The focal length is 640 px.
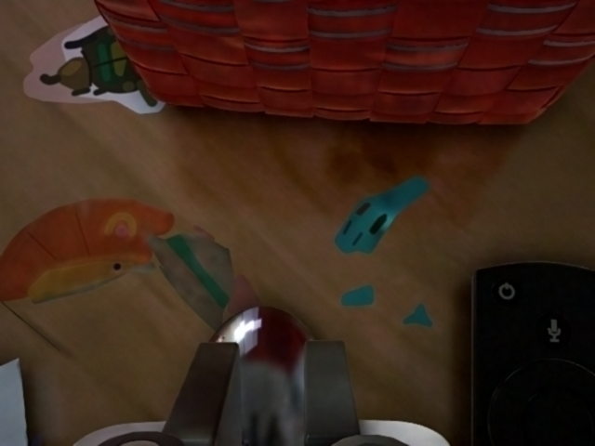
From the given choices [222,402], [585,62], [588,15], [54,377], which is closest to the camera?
[222,402]

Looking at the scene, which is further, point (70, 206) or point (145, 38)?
point (70, 206)

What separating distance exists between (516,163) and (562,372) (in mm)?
61

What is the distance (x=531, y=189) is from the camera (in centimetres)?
18.2

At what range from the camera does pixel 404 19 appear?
0.123 metres

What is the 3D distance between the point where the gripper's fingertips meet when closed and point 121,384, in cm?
6.9

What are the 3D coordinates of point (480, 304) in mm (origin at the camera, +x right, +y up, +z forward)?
(46, -20, 160)

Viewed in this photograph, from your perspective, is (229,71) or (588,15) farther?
(229,71)

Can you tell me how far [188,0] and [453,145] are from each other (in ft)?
0.305

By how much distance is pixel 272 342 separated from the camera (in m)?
0.163

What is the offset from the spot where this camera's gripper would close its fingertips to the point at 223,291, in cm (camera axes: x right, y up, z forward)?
(-1.6, 1.3, 5.9)

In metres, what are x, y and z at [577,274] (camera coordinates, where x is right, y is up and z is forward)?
(0.070, -0.013, 0.160)

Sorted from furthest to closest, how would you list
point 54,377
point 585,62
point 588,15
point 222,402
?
point 54,377 > point 585,62 > point 588,15 > point 222,402

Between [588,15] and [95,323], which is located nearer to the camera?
[588,15]

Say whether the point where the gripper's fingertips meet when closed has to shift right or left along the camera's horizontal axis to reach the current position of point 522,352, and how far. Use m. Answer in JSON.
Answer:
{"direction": "right", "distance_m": 0.059}

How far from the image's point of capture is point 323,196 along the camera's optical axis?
18.2 centimetres

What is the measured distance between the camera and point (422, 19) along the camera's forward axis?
12.2 centimetres

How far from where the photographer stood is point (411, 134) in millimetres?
187

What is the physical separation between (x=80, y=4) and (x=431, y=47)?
0.119m

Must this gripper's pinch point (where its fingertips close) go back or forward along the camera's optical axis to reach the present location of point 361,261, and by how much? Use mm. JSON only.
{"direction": "forward", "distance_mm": 61}

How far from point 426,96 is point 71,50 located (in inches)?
4.26

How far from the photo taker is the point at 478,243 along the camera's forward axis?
0.585 ft

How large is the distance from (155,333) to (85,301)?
2.1 centimetres

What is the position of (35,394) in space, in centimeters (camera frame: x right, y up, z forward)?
(-6.9, -4.5, 16.8)

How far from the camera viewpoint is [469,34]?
12.9 centimetres

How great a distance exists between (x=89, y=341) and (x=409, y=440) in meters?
0.114

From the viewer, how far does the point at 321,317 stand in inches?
6.82
